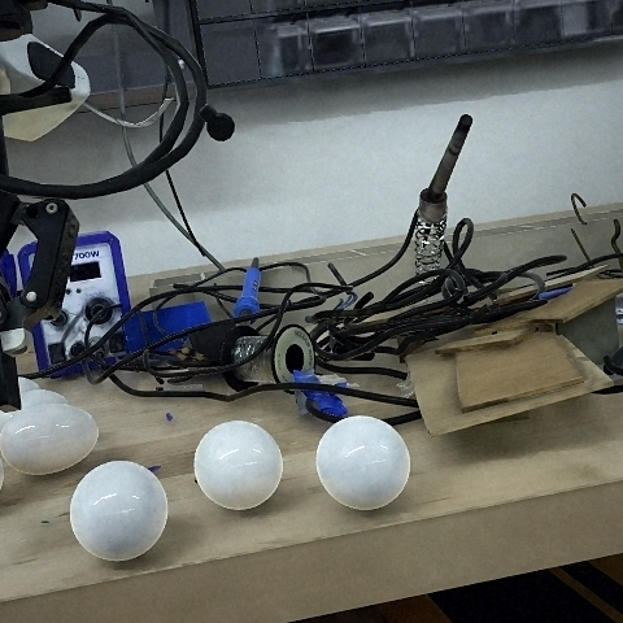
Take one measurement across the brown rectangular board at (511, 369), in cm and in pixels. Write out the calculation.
Actual size ≈ 6.7 cm
Edge pixels: (458, 383), (568, 355)
Size in pixels = √((568 − 458)² + (383 − 355)²) = 114 px
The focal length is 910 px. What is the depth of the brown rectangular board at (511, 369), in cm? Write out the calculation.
Depth = focal length × actual size ÷ size in pixels = 910 × 6.7 ÷ 114 = 53.5 cm
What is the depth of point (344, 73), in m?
1.116
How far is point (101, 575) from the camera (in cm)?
41.7
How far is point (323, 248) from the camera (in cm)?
118.0
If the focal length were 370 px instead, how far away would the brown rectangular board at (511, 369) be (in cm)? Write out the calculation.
Depth = focal length × actual size ÷ size in pixels = 370 × 6.7 ÷ 114 = 21.7 cm
